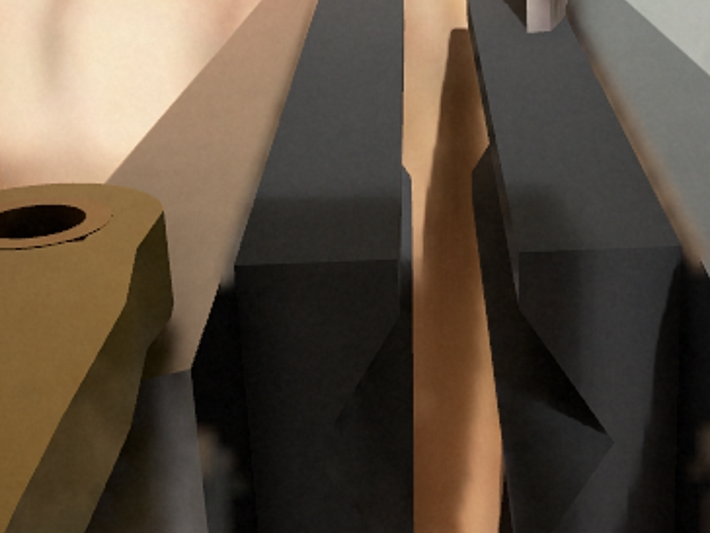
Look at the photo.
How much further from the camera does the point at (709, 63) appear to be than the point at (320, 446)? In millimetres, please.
Looks like 173 millimeters.
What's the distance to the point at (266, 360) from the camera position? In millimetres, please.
The point at (266, 360) sits about 68 millimeters away.
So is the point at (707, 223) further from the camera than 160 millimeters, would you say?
nope
